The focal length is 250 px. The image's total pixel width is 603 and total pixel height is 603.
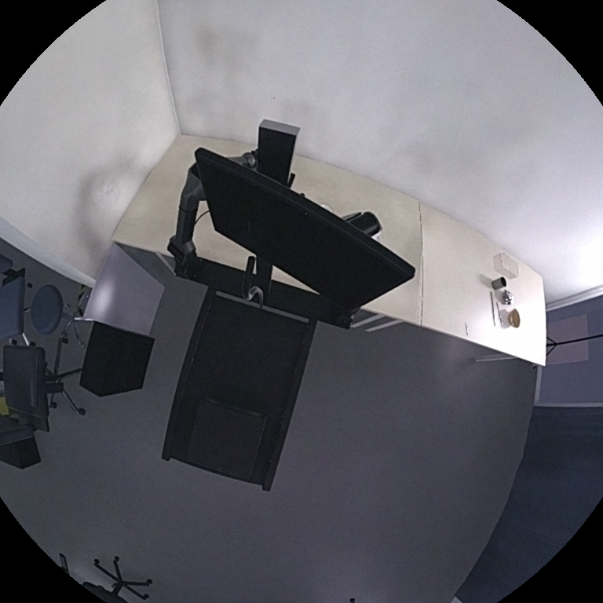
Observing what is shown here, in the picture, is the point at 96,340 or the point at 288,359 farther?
the point at 96,340

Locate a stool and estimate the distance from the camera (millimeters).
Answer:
[43,319], 943 millimeters

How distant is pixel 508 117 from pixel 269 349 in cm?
134.0

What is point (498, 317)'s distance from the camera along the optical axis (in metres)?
1.131

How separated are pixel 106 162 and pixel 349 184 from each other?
3.669 feet

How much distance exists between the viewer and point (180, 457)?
72.1 centimetres

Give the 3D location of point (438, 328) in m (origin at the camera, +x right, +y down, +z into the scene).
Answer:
(0.641, 0.127, 1.033)

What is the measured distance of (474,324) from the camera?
1082mm

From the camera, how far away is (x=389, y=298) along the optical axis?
1021mm

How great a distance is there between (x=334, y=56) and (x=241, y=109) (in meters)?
0.503

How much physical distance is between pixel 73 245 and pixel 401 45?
137.3 cm

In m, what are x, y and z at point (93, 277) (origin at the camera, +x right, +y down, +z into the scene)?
(-0.910, -0.105, 0.814)

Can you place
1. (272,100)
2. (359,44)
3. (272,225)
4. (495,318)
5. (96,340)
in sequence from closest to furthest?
(272,225) < (359,44) < (272,100) < (96,340) < (495,318)

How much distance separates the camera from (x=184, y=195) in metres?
0.559

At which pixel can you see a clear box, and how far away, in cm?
[498,262], 116.8 cm

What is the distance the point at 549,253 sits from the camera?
1089 mm

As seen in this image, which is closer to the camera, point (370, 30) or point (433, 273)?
point (370, 30)

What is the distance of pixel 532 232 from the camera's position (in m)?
1.019

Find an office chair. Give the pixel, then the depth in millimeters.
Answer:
(32, 375), 747 millimeters

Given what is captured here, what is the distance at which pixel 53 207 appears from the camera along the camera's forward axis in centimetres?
47.6
